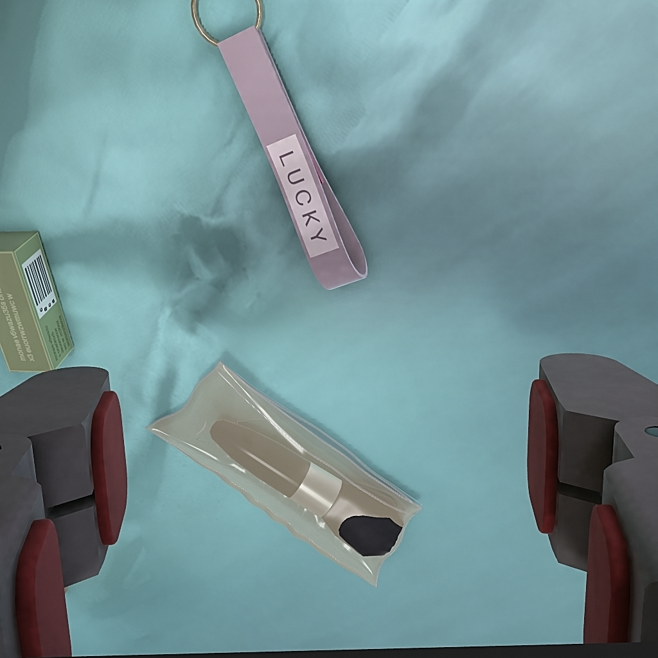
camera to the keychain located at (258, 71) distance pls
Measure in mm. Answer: 249
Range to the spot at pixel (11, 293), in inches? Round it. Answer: 12
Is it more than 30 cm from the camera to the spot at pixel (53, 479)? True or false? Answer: False.
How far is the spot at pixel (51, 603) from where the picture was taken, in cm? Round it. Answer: 11
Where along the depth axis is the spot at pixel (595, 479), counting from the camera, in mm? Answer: 147
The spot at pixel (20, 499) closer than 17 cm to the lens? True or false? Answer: True.
